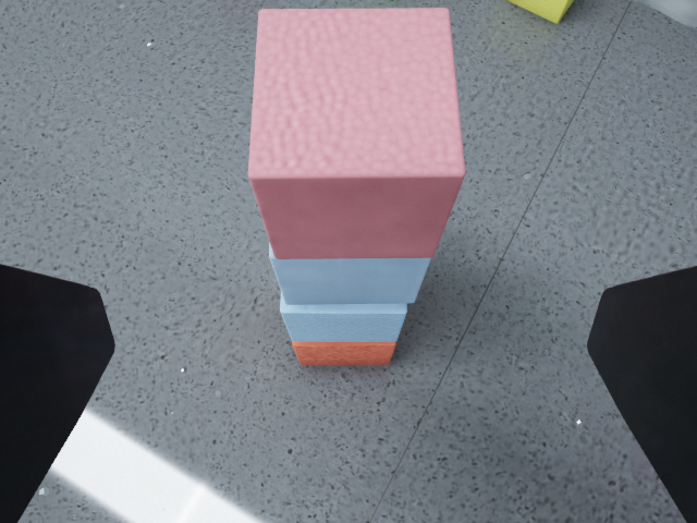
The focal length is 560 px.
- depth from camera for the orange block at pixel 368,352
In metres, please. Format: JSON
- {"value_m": 0.306}
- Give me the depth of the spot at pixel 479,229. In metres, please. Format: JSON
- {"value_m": 0.373}
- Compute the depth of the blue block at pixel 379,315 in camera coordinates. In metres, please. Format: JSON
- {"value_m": 0.244}
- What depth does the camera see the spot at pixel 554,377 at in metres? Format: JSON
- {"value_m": 0.337}
